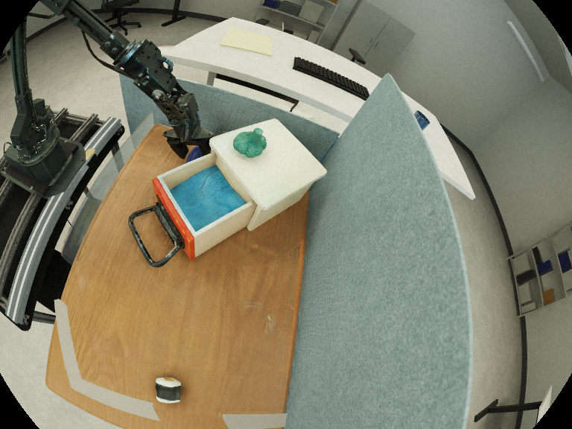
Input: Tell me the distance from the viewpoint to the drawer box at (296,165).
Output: Its depth is about 0.377 meters.
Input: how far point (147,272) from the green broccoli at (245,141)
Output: 0.258 meters
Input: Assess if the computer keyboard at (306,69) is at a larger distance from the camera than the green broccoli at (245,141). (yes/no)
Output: Yes.
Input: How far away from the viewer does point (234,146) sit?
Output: Maybe 0.328 meters.
